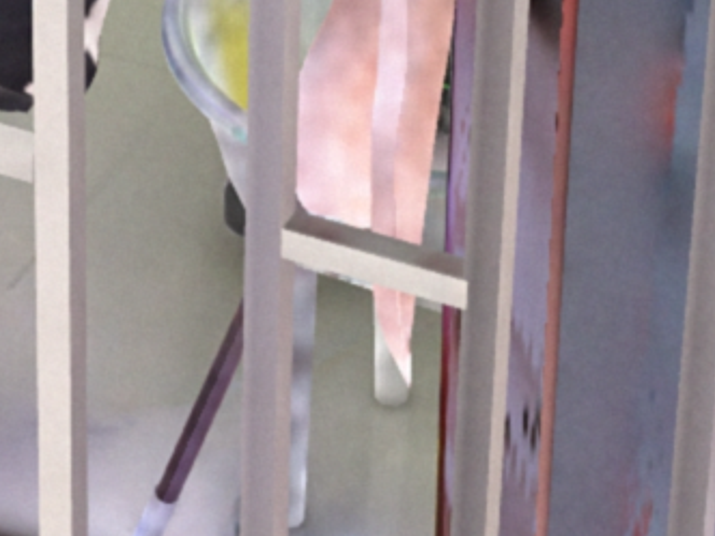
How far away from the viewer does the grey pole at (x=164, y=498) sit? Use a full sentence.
The range from the camera to the grey pole at (x=164, y=498) is 4.31 m.
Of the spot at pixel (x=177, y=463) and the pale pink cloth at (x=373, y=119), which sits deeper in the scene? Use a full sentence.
Comparing the spot at pixel (x=177, y=463) with the pale pink cloth at (x=373, y=119), the object at greater depth is the spot at pixel (x=177, y=463).
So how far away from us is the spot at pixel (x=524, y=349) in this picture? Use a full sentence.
Measured from the camera, the spot at pixel (x=524, y=349) is 3.80 m away.
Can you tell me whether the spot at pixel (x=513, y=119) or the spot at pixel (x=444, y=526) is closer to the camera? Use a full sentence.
In the depth comparison of the spot at pixel (x=513, y=119) and the spot at pixel (x=444, y=526), the closer one is the spot at pixel (x=513, y=119).
